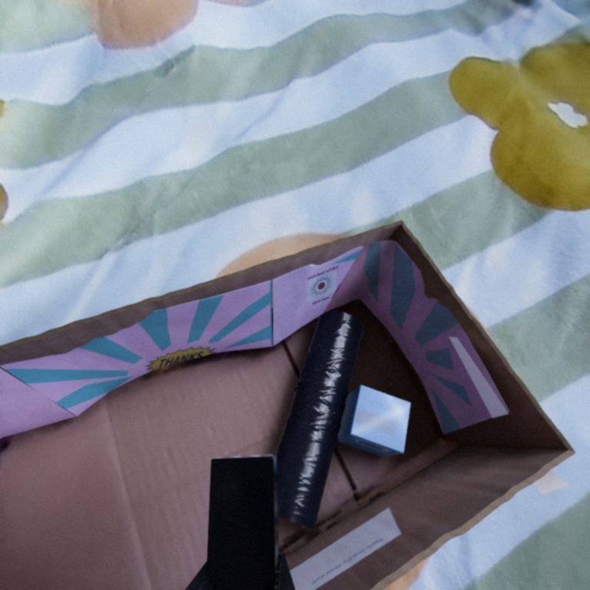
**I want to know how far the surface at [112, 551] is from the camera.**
around 22.3 centimetres

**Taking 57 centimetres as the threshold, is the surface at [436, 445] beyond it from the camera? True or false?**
false

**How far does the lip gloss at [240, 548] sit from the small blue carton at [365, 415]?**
around 15.3 centimetres

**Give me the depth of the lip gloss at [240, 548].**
around 11.0 centimetres

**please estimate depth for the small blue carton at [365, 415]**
around 24.8 centimetres

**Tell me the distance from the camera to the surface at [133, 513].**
around 23.3 centimetres

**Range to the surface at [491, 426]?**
around 24.6 centimetres

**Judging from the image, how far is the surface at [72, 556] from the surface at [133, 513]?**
around 3.7 centimetres

